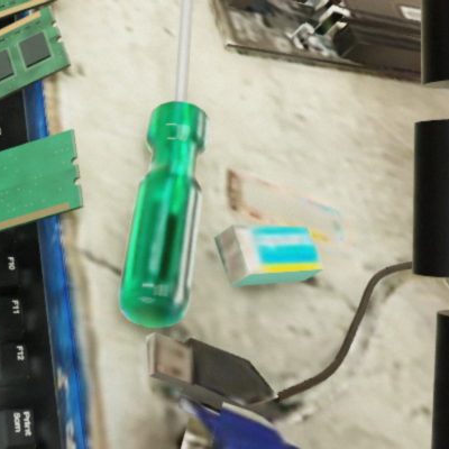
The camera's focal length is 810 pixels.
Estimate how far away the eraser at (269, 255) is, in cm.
29.8
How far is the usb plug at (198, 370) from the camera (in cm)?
26.8
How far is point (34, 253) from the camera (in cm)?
35.0
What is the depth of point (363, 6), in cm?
41.9
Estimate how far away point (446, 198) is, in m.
0.133
